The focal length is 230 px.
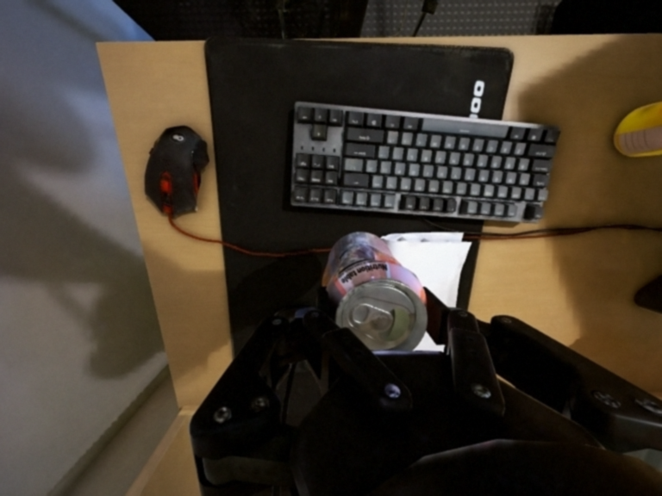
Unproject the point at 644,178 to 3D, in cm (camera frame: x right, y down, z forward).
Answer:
(47.5, -10.5, 34.7)

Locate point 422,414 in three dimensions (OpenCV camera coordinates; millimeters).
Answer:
(27, 48, 67)

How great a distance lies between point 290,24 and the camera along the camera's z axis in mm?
930

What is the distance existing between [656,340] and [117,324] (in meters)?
1.247

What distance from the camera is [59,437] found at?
0.523 m

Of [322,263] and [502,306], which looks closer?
[322,263]

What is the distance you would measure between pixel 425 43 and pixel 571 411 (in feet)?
1.295

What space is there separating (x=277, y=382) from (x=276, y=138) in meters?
0.310

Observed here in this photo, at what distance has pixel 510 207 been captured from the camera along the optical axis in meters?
0.314

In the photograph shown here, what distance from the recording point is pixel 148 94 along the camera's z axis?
1.007 ft

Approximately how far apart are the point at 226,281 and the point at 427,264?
31.7 centimetres

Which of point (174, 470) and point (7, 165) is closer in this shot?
point (174, 470)

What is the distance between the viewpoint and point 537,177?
0.310 metres

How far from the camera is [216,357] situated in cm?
40.6

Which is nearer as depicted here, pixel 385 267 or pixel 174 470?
pixel 385 267

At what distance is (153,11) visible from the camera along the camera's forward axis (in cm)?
91.0

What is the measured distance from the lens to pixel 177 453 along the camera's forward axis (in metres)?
0.381

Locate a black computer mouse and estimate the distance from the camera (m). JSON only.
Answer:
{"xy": [175, 185], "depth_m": 0.304}
